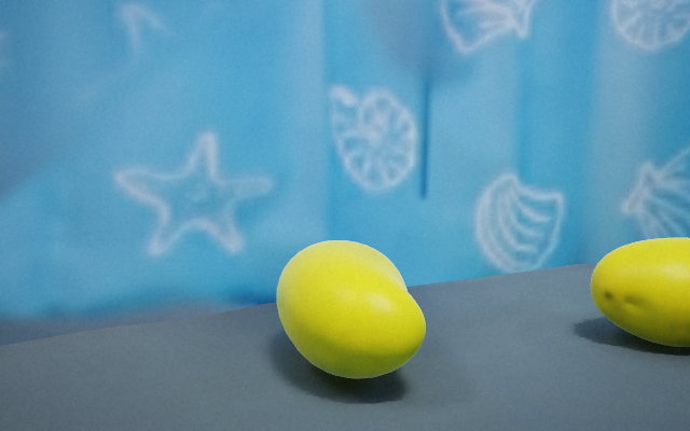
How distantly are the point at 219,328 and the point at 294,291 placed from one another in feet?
0.38

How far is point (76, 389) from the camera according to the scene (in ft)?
0.97

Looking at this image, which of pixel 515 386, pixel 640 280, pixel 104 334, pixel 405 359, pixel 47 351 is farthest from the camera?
pixel 104 334

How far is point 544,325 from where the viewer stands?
0.38 m

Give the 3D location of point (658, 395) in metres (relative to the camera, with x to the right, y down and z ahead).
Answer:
(0.141, 0.081, 0.278)

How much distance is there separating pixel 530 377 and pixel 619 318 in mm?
73

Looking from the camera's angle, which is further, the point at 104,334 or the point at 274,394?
the point at 104,334

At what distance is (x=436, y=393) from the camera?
285mm

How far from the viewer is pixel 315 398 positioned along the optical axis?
28.3 cm

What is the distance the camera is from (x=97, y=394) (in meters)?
0.29

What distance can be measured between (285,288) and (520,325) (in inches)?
6.28

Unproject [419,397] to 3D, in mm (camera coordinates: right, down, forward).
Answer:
(34, 83, 282)

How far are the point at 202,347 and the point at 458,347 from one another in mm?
145

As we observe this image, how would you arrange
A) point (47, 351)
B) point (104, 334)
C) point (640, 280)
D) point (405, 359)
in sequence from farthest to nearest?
point (104, 334) → point (47, 351) → point (640, 280) → point (405, 359)

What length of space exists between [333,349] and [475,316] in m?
0.16

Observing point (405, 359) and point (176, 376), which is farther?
point (176, 376)

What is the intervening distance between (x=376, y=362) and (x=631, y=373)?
0.13 m

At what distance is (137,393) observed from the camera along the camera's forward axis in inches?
11.45

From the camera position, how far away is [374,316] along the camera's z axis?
0.859 feet

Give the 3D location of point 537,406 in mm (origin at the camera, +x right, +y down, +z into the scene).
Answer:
(84, 83, 270)

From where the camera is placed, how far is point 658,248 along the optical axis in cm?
33.5

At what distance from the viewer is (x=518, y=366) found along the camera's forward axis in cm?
31.6

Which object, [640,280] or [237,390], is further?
[640,280]
